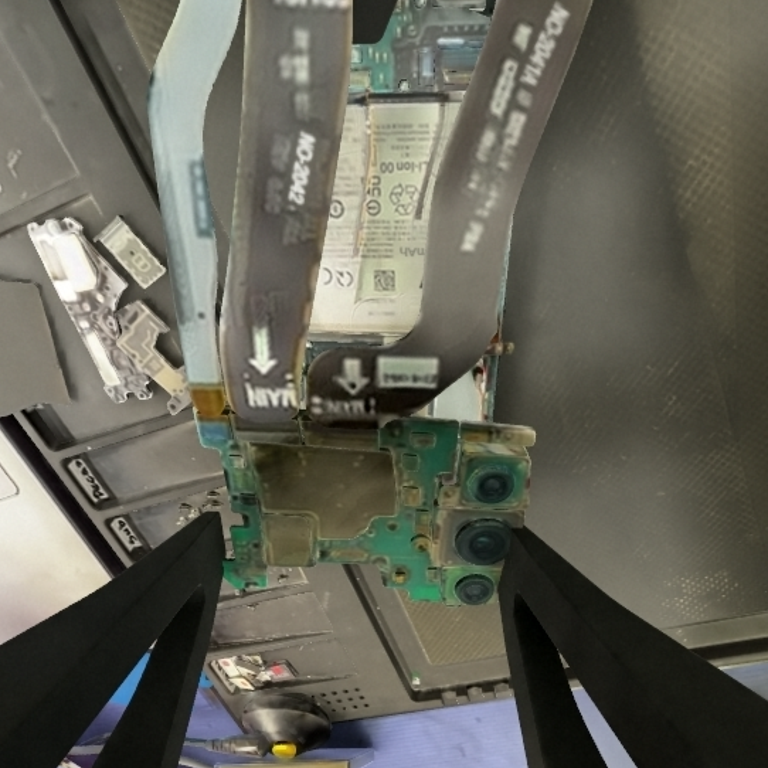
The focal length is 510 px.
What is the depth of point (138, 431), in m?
0.19
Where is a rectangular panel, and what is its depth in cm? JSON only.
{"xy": [345, 767], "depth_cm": 23.1}
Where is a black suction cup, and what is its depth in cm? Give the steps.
Location: (282, 724)
Edges: (267, 753), (270, 693)
Apparent span = √((270 - 267)² + (753 - 693)²) = 60 px
Real span ≈ 2.8 cm
Distance = focal length × real span / apparent span = 510 × 2.8 / 60 = 23.8 cm
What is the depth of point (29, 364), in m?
0.18
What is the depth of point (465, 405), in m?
0.17
